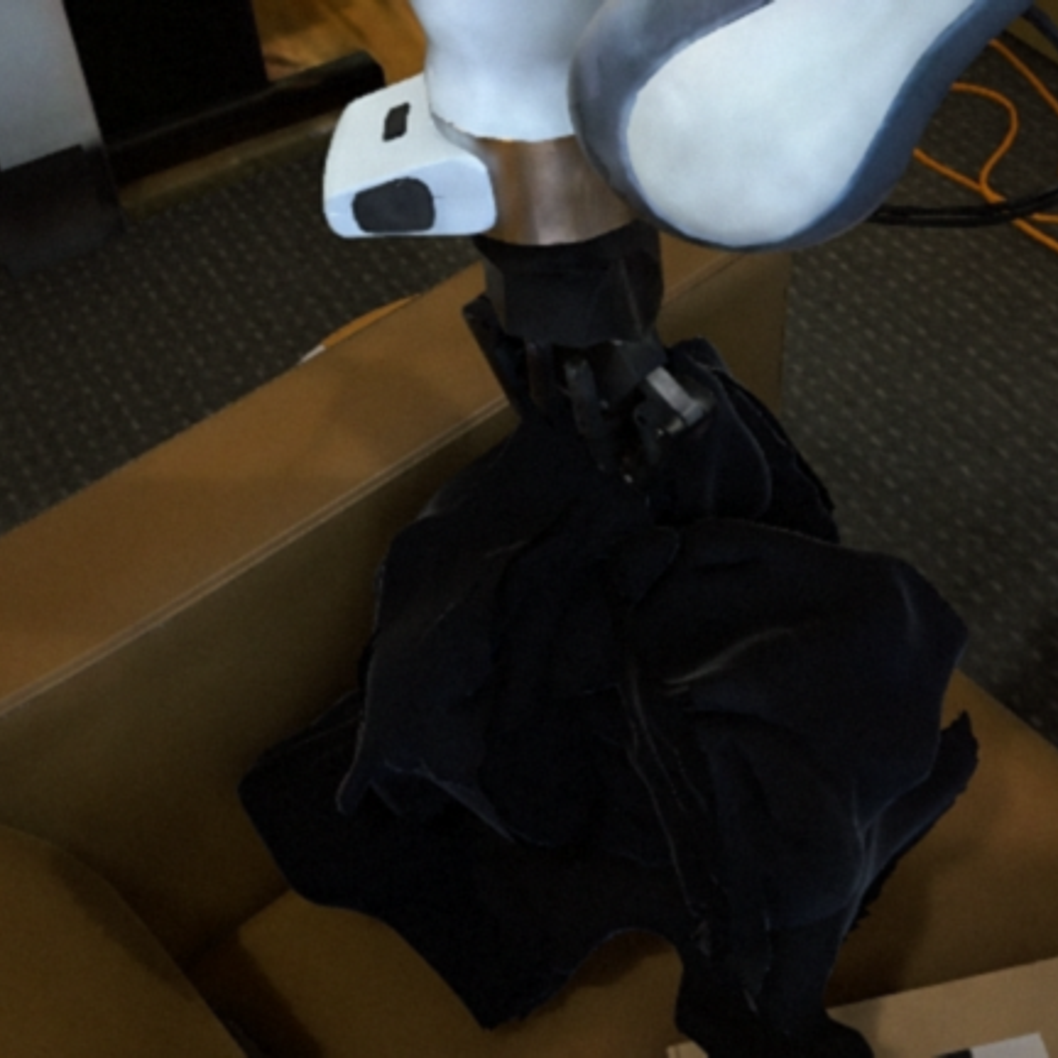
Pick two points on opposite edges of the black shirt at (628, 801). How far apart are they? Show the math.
Physical span ≈ 31.8 cm
Edges: (472, 1016), (834, 520)
Span in the image = √((834 - 472)² + (1016 - 520)²) = 614 px
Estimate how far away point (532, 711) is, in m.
0.73
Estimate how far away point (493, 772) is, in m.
0.74
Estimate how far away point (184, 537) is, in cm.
82.1
